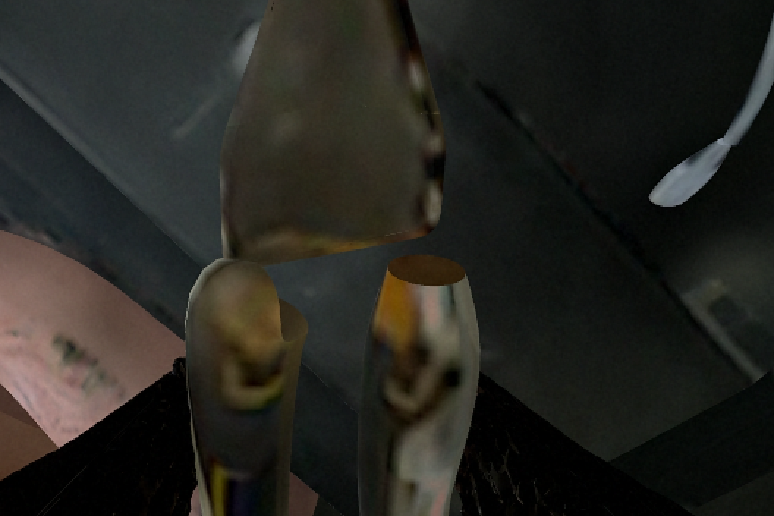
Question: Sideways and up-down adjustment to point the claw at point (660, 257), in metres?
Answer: right: 0.105m, then up: 0.002m

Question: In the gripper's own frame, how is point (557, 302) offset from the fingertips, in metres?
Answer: right: 0.075m, then down: 0.014m, then forward: 0.053m

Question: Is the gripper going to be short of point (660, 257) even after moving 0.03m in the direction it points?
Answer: yep

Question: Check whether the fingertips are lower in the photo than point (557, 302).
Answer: yep

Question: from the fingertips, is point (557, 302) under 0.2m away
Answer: yep

